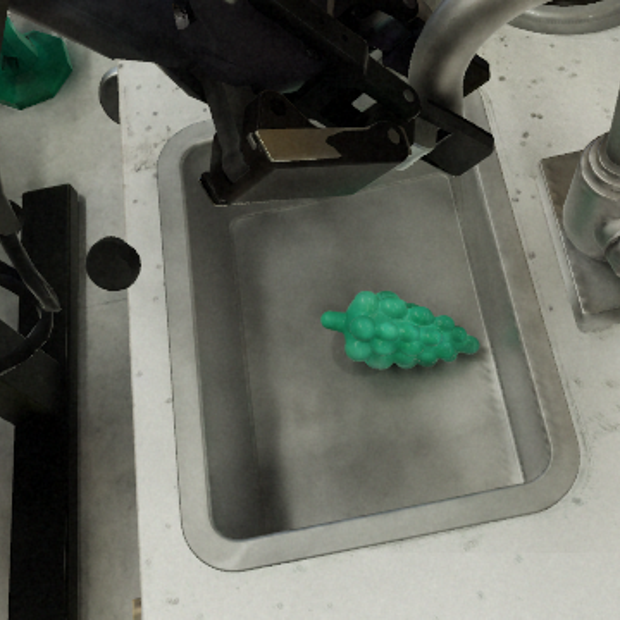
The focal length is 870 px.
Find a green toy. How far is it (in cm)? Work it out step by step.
Location: (395, 336)
Opposite edges: (384, 368), (412, 303)
Size in the image = sqrt((412 - 384)**2 + (368 - 303)**2) = 71 px
Actual size ~ 4.0 cm
Distance from the camera = focal length * actual size / size in the image = 870 * 4.0 / 71 = 49.0 cm
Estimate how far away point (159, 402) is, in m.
0.43
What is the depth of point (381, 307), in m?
0.47
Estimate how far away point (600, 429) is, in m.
0.40
